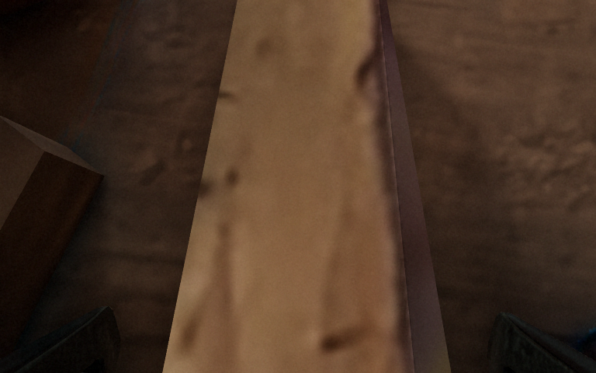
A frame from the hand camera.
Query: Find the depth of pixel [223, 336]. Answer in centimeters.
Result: ~8cm
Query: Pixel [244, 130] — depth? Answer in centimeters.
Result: ~9cm
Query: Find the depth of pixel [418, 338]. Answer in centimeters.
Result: ~8cm
